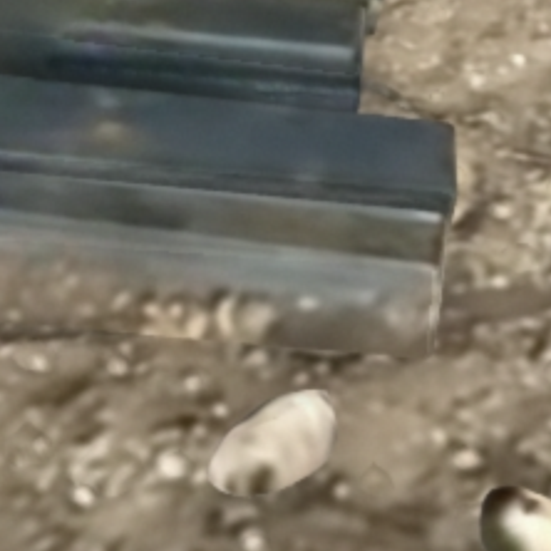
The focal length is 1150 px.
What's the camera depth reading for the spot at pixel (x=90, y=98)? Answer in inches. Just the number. 10.4
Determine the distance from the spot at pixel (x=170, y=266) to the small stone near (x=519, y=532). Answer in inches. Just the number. 3.2
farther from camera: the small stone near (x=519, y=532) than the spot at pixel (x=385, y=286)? no
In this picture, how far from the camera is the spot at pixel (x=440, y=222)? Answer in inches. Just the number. 9.3
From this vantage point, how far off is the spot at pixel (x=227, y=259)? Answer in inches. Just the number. 8.9
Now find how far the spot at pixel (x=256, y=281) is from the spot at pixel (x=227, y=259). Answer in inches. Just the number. 0.3
